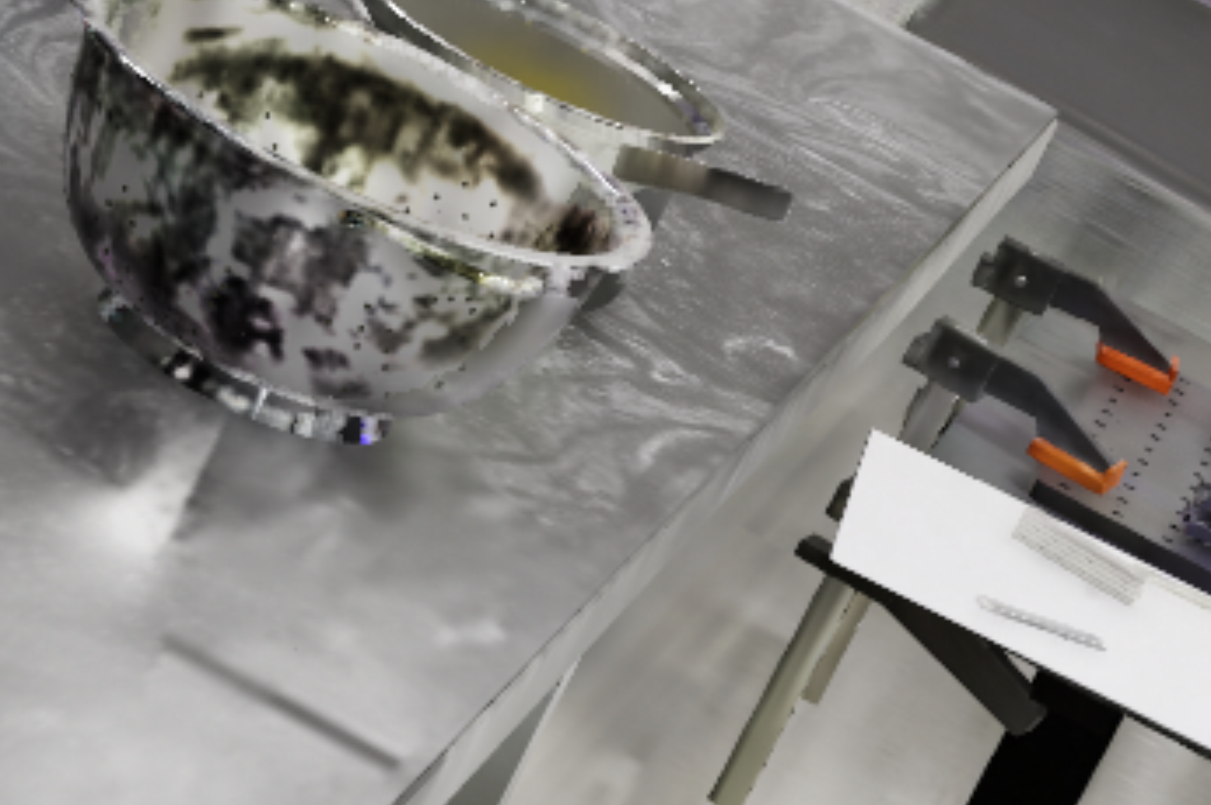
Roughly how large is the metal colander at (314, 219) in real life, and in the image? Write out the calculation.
Real span ≈ 20.5 cm
Opposite edges: (77, 55), (524, 365)
Span in the image = sqrt((524 - 77)^2 + (365 - 55)^2) = 544 px
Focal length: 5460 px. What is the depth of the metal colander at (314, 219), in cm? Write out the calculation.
Distance from the camera = focal length * real span / span in the image = 5460 * 20.5 / 544 = 205.8 cm
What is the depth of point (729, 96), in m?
2.893
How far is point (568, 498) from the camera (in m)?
2.165
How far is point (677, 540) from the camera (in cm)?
226.3
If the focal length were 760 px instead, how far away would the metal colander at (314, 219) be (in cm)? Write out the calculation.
Distance from the camera = focal length * real span / span in the image = 760 * 20.5 / 544 = 28.6 cm
